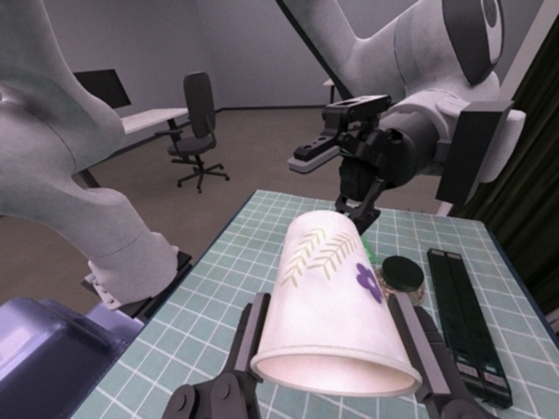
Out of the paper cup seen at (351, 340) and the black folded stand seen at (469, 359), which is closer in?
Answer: the paper cup
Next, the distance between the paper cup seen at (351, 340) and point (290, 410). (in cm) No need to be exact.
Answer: 33 centimeters
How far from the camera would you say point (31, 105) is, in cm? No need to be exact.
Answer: 26 centimeters
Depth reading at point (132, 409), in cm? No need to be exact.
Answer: 30 centimeters
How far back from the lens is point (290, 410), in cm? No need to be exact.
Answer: 29 centimeters
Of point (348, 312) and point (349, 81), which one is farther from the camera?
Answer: point (349, 81)
